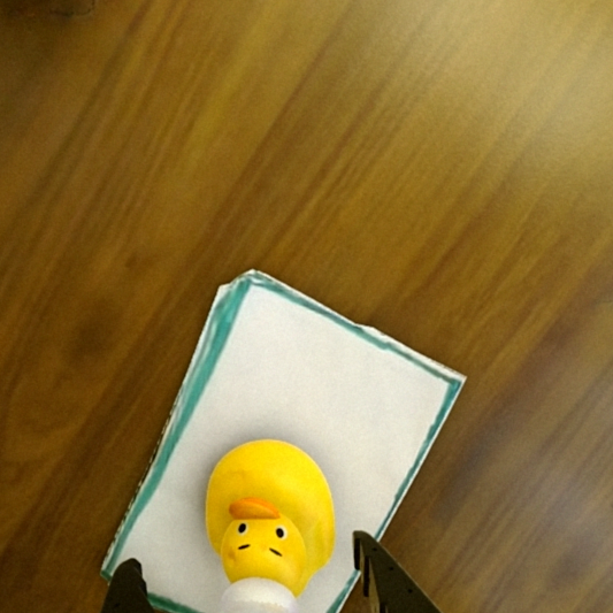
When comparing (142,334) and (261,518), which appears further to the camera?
(142,334)

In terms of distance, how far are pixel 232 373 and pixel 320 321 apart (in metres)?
0.04

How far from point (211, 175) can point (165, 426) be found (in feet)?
0.34

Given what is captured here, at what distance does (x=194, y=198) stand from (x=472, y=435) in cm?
15.2

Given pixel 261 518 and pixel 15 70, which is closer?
pixel 261 518

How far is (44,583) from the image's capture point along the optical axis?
0.582 ft

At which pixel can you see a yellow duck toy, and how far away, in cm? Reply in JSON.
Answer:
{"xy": [253, 483], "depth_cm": 14.2}

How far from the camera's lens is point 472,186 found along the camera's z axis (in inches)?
6.18

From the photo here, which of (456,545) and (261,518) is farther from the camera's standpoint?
(456,545)

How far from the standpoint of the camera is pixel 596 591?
0.589 ft

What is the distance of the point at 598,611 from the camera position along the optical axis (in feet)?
0.59

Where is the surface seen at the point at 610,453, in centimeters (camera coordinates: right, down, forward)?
(13.4, 6.5, 17.1)

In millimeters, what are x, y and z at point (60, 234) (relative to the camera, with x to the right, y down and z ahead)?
(-97, -28, 159)

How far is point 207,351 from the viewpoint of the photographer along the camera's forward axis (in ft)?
0.53

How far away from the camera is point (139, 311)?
16.3cm

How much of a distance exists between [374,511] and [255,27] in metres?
0.20

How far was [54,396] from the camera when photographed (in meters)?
0.17

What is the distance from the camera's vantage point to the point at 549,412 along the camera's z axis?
0.17 m
